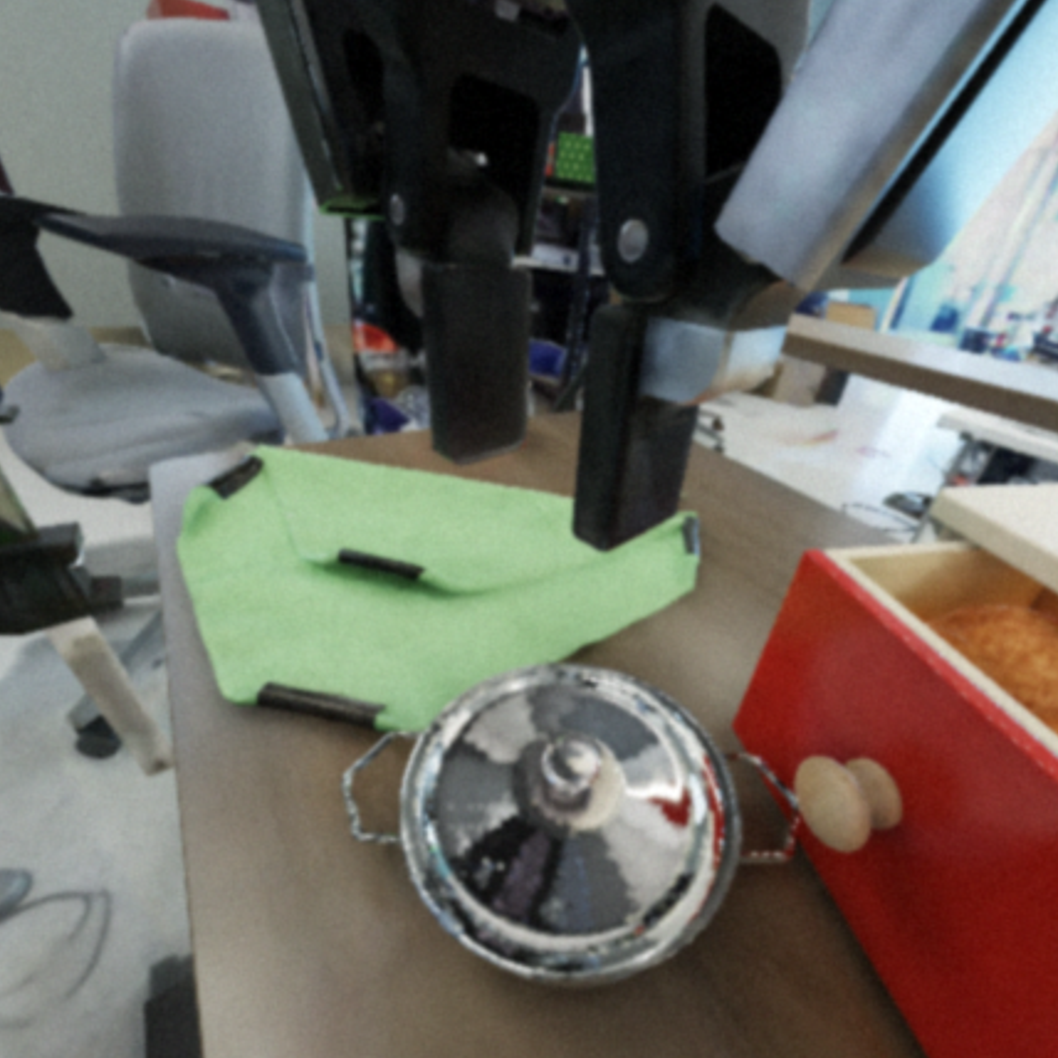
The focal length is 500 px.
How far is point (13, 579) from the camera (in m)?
0.220
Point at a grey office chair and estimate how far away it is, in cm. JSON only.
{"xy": [226, 218], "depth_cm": 89.5}
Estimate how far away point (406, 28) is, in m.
0.065
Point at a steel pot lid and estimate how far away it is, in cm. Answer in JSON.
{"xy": [542, 799], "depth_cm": 14.8}
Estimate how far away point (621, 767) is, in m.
0.161
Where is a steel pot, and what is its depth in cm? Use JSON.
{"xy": [685, 938], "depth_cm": 12.4}
